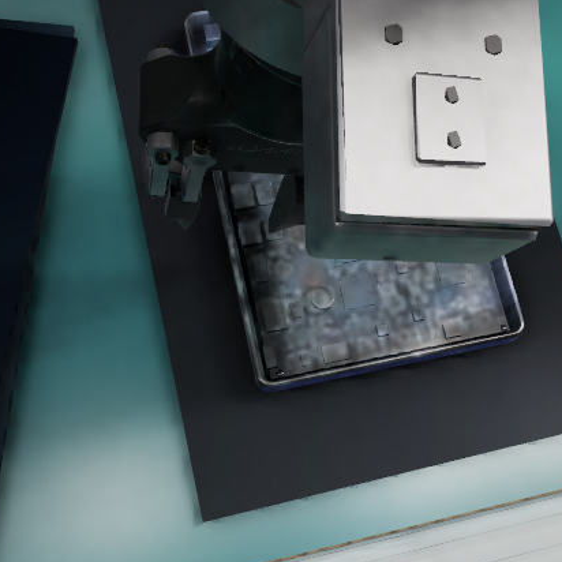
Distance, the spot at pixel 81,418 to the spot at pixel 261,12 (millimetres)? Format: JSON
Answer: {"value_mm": 278}
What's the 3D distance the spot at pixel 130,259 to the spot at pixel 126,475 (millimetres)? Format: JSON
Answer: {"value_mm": 111}
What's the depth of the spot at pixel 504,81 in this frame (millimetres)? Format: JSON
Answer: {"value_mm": 146}
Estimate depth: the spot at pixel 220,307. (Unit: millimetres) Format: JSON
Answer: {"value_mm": 425}
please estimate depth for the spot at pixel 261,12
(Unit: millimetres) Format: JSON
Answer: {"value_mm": 181}
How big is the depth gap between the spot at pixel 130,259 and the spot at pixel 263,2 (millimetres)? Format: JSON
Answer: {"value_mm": 259}
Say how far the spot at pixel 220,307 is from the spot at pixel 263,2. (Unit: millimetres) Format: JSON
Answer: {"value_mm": 260}
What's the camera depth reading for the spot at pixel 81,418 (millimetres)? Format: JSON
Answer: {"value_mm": 410}
